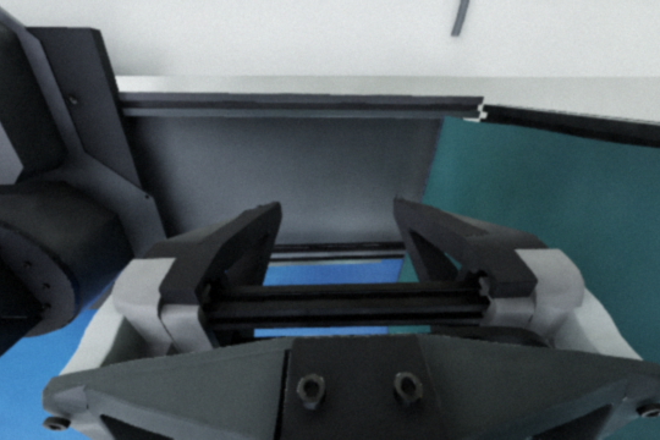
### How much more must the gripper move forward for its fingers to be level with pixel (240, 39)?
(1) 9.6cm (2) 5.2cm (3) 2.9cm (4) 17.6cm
(4) 17.6cm

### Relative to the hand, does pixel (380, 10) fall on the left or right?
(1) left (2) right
(2) right

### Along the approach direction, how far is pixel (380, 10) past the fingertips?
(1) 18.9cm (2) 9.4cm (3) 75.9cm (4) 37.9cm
(1) 18.9cm

